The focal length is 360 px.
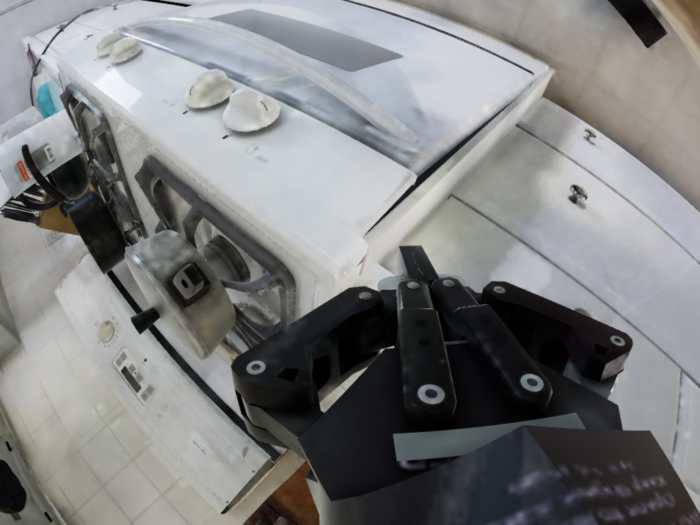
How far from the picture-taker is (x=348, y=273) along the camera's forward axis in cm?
25.3

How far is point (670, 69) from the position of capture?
52.9 cm

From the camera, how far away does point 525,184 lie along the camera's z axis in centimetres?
43.8

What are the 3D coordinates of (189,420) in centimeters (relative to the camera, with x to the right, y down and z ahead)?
(-32.7, 32.1, 62.3)

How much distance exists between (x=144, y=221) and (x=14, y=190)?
1.171 feet

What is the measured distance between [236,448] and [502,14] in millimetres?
1223

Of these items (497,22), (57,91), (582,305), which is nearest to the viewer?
(582,305)

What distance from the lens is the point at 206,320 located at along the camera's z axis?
0.337 meters

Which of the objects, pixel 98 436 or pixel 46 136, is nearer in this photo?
pixel 46 136

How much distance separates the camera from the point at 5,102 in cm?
80.1

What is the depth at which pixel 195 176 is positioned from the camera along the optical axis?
30.3cm

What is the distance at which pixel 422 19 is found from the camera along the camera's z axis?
753 millimetres

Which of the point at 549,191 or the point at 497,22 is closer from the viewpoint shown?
the point at 549,191

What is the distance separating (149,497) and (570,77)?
1.469 m

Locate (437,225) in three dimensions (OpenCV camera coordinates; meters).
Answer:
(0.090, -0.037, 0.354)

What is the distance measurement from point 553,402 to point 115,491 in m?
0.918

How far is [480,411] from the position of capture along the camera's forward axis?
0.075 m
